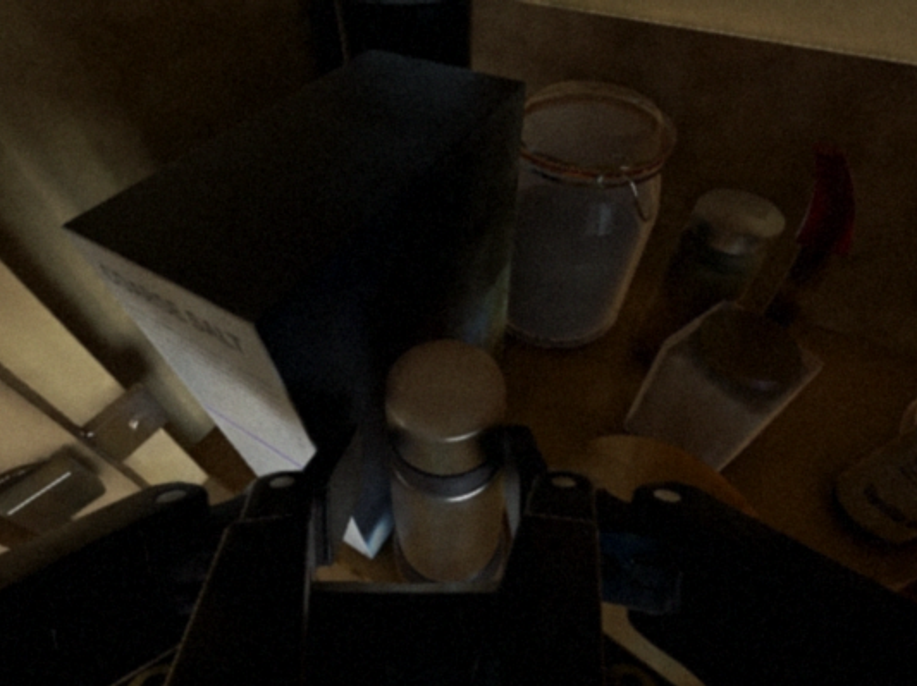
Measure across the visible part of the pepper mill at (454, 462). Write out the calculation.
True size ~ 3.4 cm
Edges: (388, 462), (504, 462)
Apparent size = 504 - 388 = 116 px
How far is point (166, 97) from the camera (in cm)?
17.6
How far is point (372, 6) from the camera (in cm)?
19.7
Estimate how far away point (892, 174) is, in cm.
24.4
